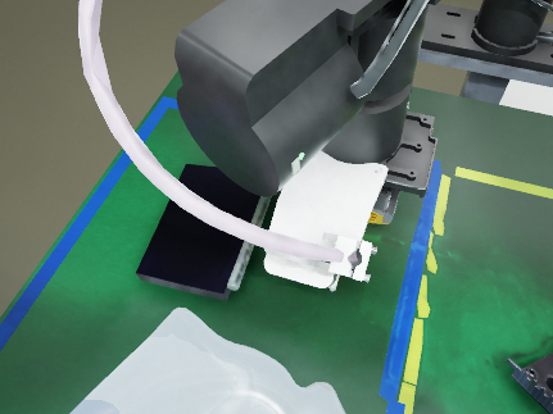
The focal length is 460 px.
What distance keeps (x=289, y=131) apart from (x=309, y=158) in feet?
0.074

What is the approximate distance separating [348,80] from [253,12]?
0.151 ft

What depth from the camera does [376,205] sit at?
0.958ft

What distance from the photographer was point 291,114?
0.172 meters

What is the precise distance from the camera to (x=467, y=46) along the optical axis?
17.89 inches

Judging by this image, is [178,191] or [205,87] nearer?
[205,87]

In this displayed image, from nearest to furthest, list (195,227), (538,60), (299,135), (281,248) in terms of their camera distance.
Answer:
1. (299,135)
2. (281,248)
3. (195,227)
4. (538,60)

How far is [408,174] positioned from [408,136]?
3.4 centimetres

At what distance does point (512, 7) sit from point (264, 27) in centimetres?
35.2

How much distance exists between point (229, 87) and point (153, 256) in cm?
22.2

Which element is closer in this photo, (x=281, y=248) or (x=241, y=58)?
(x=241, y=58)

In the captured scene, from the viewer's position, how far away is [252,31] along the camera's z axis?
0.525 ft

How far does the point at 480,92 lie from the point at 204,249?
361 mm

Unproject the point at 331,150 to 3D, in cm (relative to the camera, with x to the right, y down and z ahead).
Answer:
(3.3, -3.4, 27.3)

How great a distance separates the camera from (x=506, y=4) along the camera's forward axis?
1.338 ft

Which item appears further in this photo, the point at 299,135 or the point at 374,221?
the point at 374,221

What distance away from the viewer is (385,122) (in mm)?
246

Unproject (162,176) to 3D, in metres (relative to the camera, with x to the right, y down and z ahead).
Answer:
(-0.045, -0.012, 0.188)

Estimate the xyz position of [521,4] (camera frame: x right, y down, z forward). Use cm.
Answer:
(22.3, -18.5, 40.0)

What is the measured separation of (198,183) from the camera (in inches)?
15.10

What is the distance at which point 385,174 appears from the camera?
0.267 m

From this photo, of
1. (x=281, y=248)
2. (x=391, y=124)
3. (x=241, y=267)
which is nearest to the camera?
(x=281, y=248)

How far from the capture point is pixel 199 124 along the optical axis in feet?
0.641
